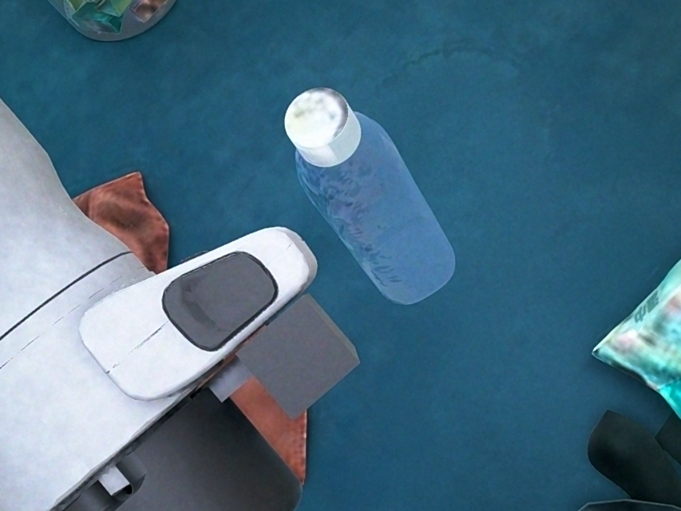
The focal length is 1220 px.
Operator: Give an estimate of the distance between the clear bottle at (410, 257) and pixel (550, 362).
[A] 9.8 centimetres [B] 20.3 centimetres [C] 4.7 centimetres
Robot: [A] 9.8 centimetres
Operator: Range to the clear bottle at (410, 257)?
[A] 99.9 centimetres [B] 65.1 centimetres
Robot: [B] 65.1 centimetres
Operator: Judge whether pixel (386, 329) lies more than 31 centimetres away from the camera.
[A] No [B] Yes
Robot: [B] Yes
